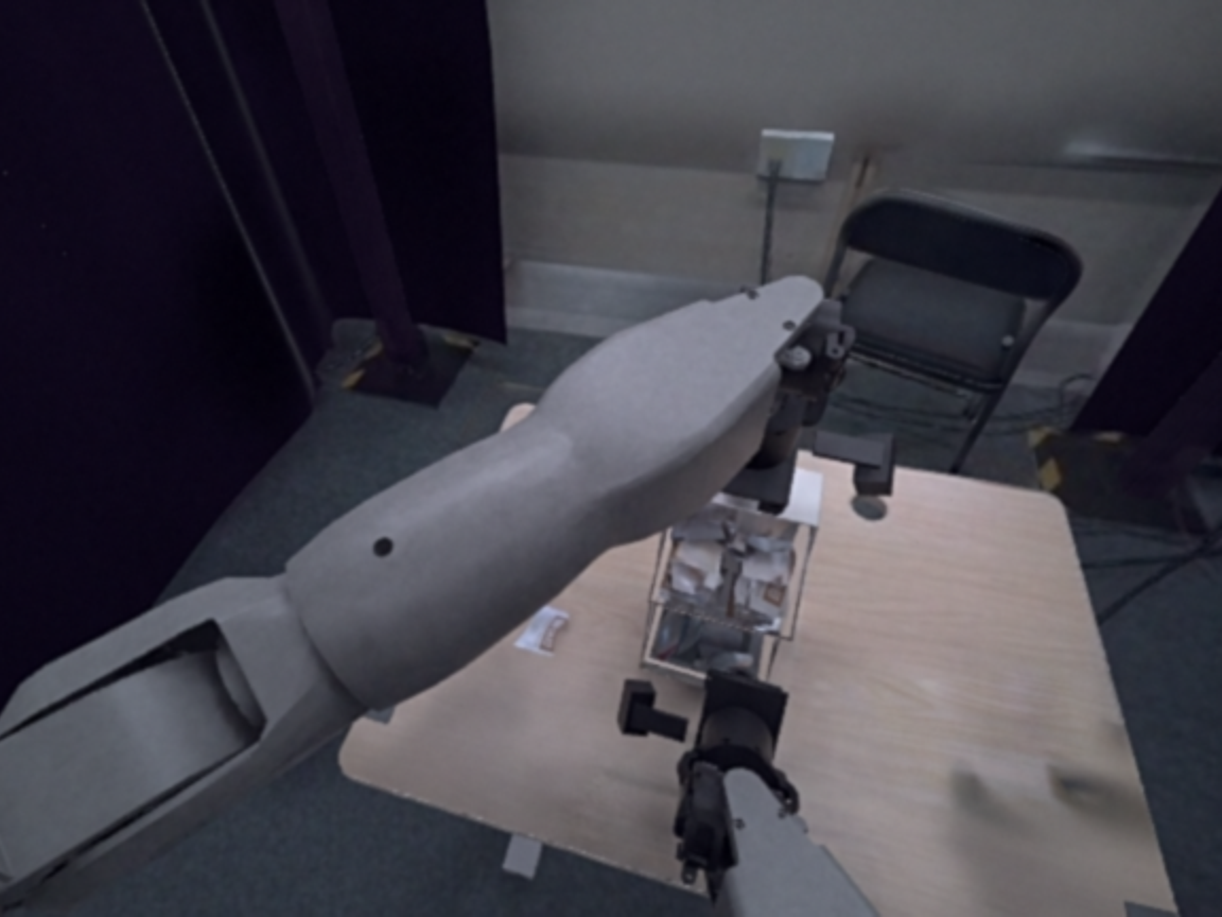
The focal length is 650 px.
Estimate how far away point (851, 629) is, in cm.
77.1
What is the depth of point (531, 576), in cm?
32.7
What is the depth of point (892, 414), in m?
2.020
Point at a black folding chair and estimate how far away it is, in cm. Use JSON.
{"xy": [921, 321], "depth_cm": 156.2}
